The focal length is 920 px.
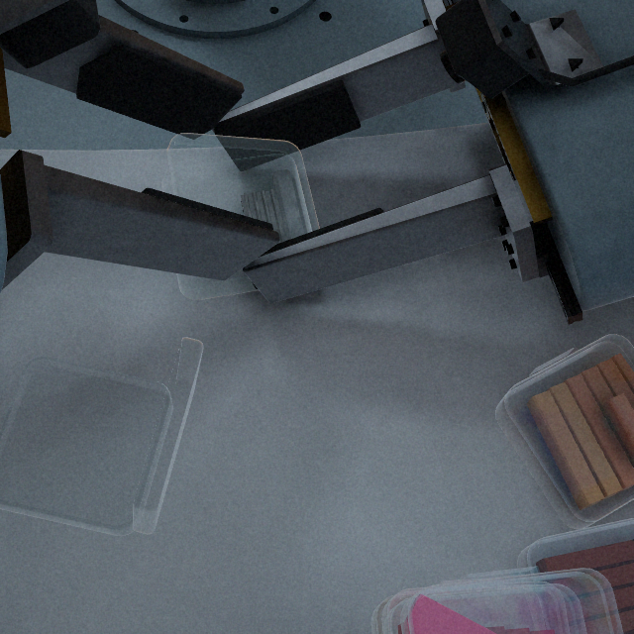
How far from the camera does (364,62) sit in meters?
0.337

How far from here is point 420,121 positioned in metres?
0.860

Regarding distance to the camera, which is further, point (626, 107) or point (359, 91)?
point (359, 91)

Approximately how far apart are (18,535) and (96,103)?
0.149 m

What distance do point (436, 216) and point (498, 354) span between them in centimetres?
7.0

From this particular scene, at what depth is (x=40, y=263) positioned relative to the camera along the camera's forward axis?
35.3 centimetres

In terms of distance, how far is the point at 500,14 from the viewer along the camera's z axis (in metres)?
0.288

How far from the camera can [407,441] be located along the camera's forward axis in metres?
0.334

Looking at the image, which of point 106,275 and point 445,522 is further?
point 106,275

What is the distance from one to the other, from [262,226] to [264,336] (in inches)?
2.25

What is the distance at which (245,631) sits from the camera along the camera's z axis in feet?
0.996

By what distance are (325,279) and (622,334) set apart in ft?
0.390

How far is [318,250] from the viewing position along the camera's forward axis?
0.315m

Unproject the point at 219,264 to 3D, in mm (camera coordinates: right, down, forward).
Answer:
(-33, -18, 309)

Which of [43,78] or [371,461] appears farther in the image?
[371,461]

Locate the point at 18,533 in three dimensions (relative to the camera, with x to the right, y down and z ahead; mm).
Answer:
(-101, 73, 311)

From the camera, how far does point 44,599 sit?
0.303 m

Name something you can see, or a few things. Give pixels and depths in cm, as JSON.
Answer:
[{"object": "clear container", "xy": [77, 450], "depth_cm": 32.3}]
